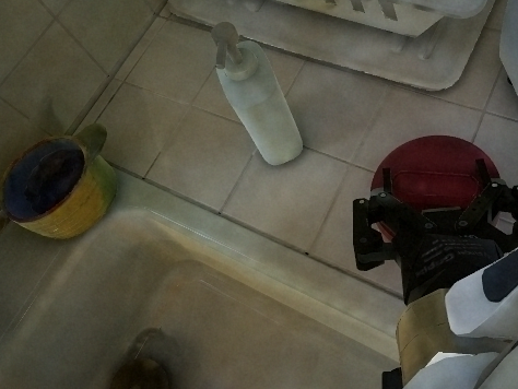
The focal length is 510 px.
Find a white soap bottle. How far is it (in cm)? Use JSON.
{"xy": [268, 112], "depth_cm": 48.4}
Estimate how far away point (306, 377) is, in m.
0.656
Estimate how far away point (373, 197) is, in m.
0.435
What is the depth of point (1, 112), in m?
0.561
